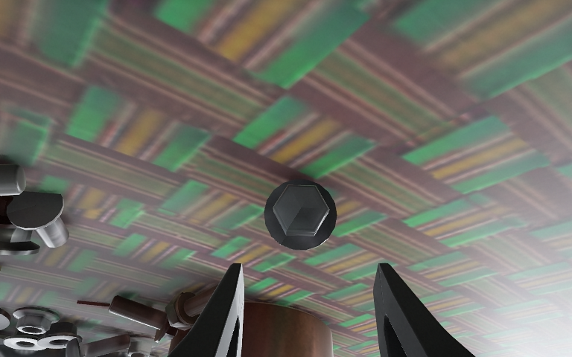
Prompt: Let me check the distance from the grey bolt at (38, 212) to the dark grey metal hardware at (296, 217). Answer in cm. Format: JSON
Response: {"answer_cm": 9.8}

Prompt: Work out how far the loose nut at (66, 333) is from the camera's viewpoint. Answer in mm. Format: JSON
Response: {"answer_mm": 271}

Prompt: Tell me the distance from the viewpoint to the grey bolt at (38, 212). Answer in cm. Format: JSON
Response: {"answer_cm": 15.4}

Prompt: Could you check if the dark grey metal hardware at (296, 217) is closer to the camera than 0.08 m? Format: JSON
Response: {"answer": false}

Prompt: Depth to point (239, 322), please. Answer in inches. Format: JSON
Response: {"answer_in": 4.7}

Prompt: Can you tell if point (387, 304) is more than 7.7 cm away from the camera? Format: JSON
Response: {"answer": true}

